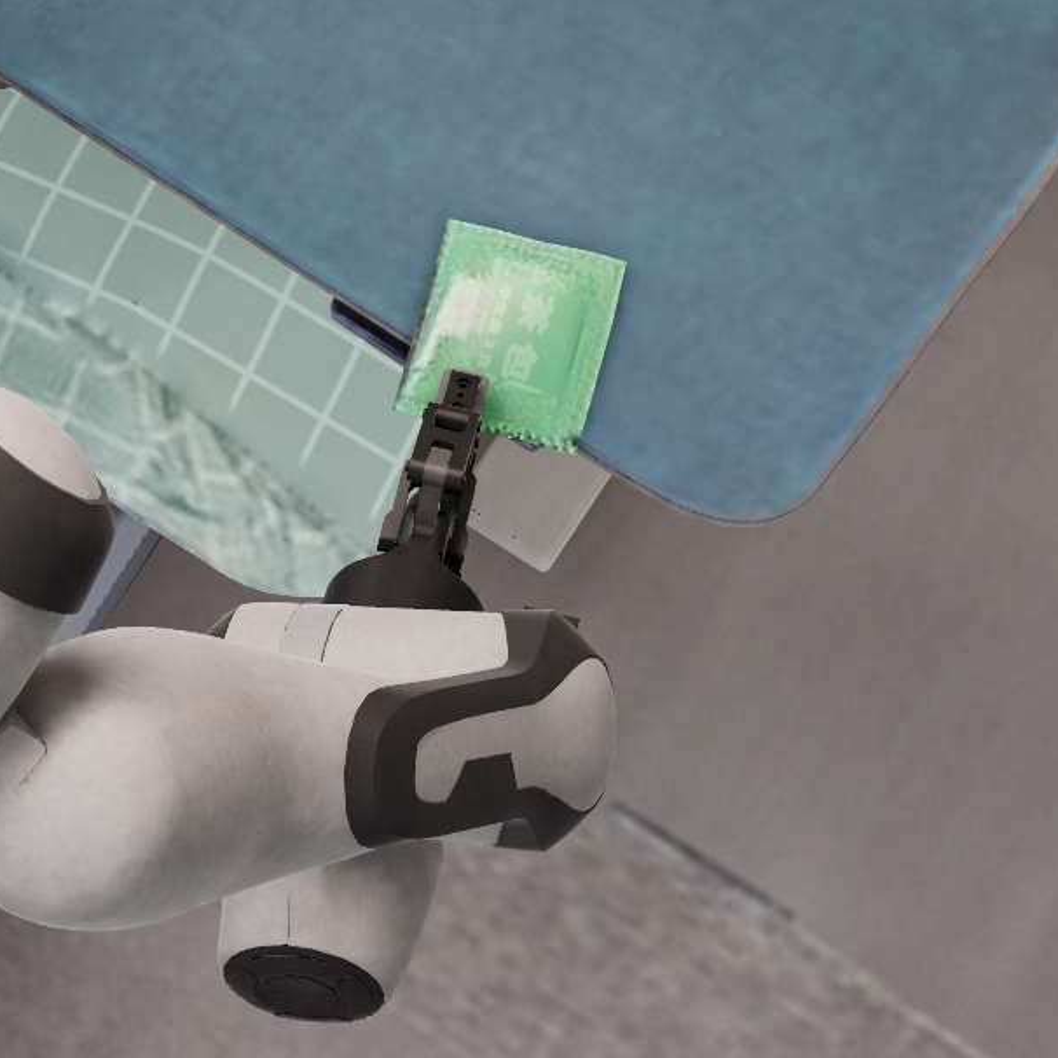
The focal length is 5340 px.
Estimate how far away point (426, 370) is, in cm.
248.9
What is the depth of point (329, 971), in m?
2.231
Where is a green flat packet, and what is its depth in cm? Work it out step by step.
Location: (554, 294)
Edge pixels: (486, 431), (534, 239)
Apparent size = √((534 − 486)² + (431 − 239)²) = 198 px
True size ≈ 9.5 cm
Depth = focal length × true size / apparent size = 5340 × 9.5 / 198 = 256.2 cm
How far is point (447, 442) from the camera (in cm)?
239.1
